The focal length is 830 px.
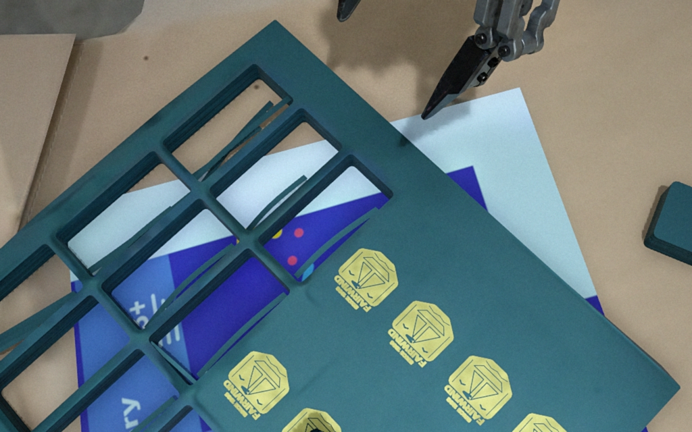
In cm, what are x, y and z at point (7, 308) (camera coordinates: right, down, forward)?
(-21.9, 6.0, 53.8)

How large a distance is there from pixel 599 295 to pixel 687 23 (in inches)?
8.24

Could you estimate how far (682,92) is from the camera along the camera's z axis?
0.56m

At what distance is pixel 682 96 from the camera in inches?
22.22

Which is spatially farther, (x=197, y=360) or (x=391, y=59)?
(x=391, y=59)

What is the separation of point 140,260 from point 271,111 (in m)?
0.13

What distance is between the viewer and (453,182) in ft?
1.73

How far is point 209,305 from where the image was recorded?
0.53m

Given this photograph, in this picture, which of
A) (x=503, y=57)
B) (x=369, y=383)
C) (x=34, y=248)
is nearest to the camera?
(x=503, y=57)

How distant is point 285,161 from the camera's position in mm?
559

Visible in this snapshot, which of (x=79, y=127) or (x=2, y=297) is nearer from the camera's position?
(x=2, y=297)

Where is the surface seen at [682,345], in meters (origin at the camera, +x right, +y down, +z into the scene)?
(0.207, 0.080, 0.512)

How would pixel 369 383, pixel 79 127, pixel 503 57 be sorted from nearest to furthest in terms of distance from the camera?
pixel 503 57 < pixel 369 383 < pixel 79 127

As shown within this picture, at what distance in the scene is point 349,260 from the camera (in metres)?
0.51

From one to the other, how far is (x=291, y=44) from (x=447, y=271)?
0.617 feet

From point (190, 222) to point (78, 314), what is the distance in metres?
0.09

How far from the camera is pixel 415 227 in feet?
1.70

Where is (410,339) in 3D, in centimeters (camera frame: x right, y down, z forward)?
(3.9, 7.4, 49.6)

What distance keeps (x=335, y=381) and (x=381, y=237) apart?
9.3 cm

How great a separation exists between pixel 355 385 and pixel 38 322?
0.20 meters

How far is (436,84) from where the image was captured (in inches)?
22.66

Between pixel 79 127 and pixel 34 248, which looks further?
pixel 79 127

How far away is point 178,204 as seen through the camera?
53.0 cm
